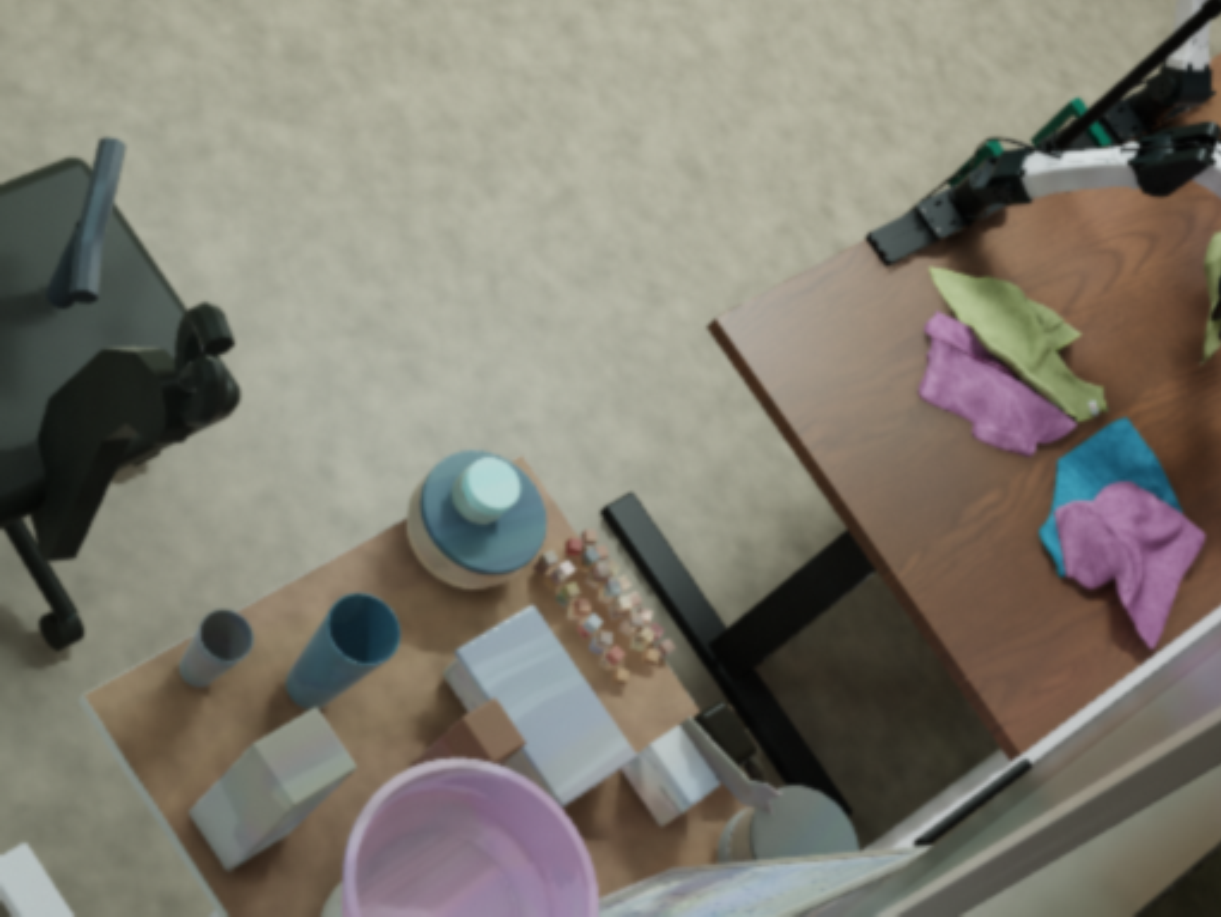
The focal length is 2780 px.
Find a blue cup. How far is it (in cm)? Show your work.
Position in the image: (362, 638)
Edge pixels: (316, 629), (363, 677)
Size in the image = sqrt((363 - 316)^2 + (677 - 629)^2) = 67 px
Real size: about 8.4 cm
Distance = focal length * real size / size in the image = 2780 * 8.4 / 67 = 348.5 cm
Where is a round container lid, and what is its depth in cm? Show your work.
Position in the image: (503, 544)
Edge pixels: (435, 465), (530, 560)
Size in the image = sqrt((530 - 435)^2 + (560 - 465)^2) = 134 px
Real size: about 18.0 cm
Distance = focal length * real size / size in the image = 2780 * 18.0 / 134 = 373.4 cm
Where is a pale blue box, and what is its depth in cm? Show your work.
Position in the image: (501, 662)
Edge pixels: (493, 627), (598, 782)
Size in the image = sqrt((598 - 493)^2 + (782 - 627)^2) = 187 px
Real size: about 24.8 cm
Distance = focal length * real size / size in the image = 2780 * 24.8 / 187 = 368.7 cm
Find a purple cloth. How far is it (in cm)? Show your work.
Position in the image: (1090, 544)
Edge pixels: (1073, 501), (1177, 590)
Size in the image = sqrt((1177 - 1073)^2 + (590 - 501)^2) = 137 px
Real size: about 22.2 cm
Distance = focal length * real size / size in the image = 2780 * 22.2 / 137 = 450.5 cm
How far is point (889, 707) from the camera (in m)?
4.972
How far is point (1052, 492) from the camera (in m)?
4.389
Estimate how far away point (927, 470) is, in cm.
428.5
